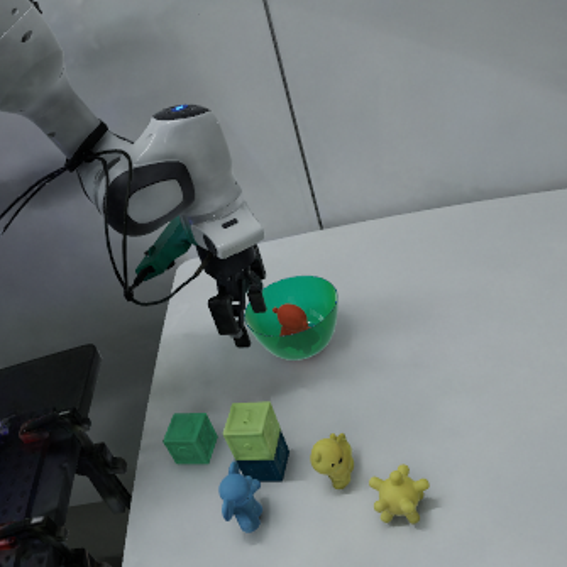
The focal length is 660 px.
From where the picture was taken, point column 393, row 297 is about 112 cm away.
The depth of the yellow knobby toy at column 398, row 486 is 74 cm.
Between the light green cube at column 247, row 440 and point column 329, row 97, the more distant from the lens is point column 329, row 97.
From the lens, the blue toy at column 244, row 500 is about 77 cm away.
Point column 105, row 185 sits 74 cm from the camera.
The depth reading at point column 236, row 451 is 82 cm.
